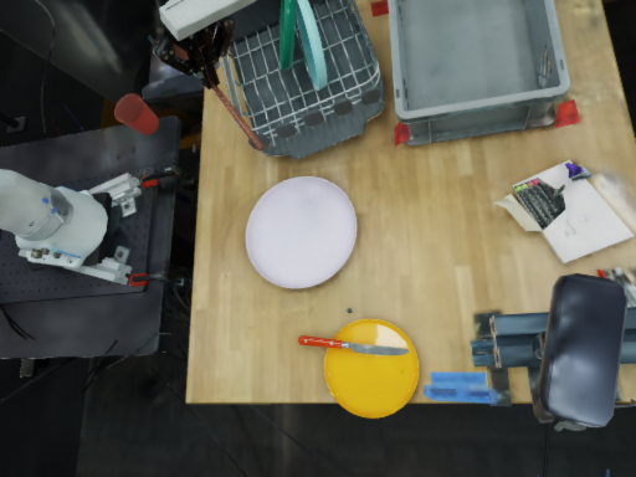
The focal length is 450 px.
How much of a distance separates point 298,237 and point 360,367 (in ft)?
0.964

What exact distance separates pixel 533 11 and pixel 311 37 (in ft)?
1.468

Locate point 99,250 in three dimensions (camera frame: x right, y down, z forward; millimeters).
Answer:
(-490, 27, 1003)

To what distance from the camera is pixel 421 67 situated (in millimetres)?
980

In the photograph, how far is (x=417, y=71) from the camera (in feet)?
3.217

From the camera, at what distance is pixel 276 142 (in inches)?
39.70

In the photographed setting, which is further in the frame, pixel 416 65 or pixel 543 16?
pixel 416 65

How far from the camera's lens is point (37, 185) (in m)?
0.877

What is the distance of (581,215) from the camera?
2.611 feet

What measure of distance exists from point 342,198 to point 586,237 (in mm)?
459

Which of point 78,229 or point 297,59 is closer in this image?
point 78,229

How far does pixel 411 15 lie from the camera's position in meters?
1.024

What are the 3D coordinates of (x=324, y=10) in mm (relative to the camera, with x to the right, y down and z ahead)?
(16, -536, 1050)

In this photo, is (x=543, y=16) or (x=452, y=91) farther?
(x=452, y=91)

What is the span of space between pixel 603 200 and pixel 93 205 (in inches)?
40.86

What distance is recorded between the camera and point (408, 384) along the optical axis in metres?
0.809

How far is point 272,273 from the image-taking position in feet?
3.101
